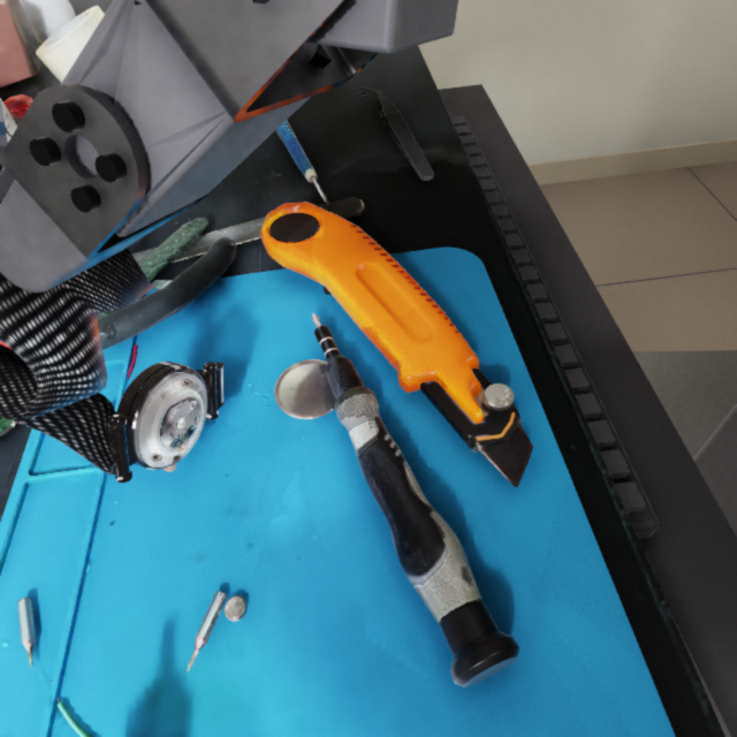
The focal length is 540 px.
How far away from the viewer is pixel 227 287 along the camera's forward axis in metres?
0.26

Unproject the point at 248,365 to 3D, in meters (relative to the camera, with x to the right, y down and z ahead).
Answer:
(-0.050, -0.001, 0.226)

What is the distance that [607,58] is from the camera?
1329mm

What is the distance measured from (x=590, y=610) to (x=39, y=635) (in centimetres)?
16.4

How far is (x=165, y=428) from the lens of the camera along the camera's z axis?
0.16 metres

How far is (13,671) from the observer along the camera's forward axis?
0.16 meters

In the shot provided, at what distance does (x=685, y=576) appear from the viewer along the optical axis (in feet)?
0.87

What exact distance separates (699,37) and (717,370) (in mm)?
1160

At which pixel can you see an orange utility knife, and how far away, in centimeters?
(333, 253), 24.0 centimeters

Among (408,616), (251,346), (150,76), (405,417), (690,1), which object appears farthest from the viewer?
(690,1)

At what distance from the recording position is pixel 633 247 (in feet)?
4.51

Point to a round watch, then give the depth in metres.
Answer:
(162,440), 0.164 metres

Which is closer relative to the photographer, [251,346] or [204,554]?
[204,554]

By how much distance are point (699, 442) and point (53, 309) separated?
59.0 centimetres

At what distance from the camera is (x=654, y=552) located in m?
0.27

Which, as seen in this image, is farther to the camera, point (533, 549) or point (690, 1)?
point (690, 1)

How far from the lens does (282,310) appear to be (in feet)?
0.81

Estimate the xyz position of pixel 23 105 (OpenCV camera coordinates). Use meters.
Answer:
(-0.260, -0.198, 0.406)

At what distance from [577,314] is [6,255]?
0.35 meters
